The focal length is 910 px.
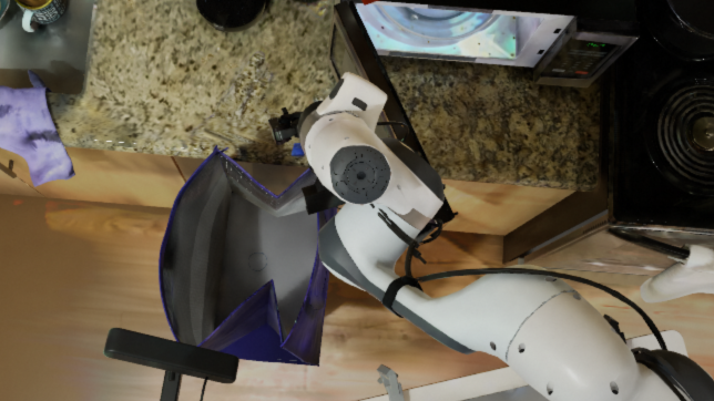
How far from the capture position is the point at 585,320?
0.938m

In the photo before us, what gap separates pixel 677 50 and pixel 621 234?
1.168ft

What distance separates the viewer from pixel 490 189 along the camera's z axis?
1882mm

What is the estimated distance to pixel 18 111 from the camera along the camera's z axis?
5.320ft

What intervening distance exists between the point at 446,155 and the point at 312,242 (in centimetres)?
33.8

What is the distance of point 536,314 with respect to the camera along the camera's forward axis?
0.948 meters

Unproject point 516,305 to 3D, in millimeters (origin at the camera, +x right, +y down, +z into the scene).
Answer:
(168, 111, 962)

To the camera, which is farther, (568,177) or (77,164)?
(77,164)

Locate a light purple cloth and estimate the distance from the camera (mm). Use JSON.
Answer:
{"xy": [17, 125], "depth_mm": 1621}

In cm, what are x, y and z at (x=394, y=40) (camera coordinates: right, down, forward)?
(6.7, -28.9, 165.1)

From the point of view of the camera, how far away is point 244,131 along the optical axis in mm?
1658

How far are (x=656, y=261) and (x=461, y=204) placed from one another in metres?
0.458

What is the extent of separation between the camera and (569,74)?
163.2cm

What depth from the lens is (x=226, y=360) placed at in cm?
119.4

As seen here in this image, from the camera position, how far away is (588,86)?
1684 millimetres

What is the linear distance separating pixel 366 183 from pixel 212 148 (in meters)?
0.666

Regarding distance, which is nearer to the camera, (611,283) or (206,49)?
(206,49)

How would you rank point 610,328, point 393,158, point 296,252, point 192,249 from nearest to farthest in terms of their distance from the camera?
1. point 610,328
2. point 393,158
3. point 192,249
4. point 296,252
